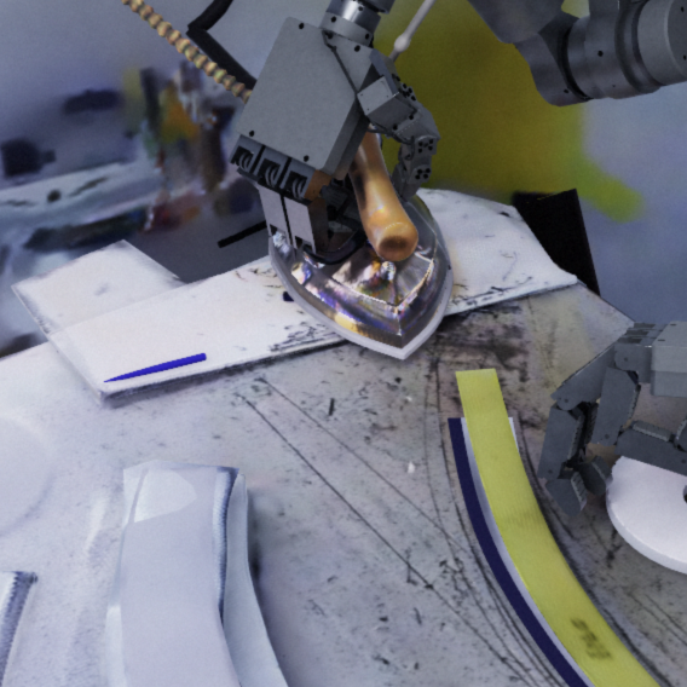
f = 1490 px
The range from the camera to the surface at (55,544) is 1.05m.
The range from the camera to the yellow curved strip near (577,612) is 0.99m.
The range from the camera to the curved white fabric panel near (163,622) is 0.92m.
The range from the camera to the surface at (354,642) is 0.97m.
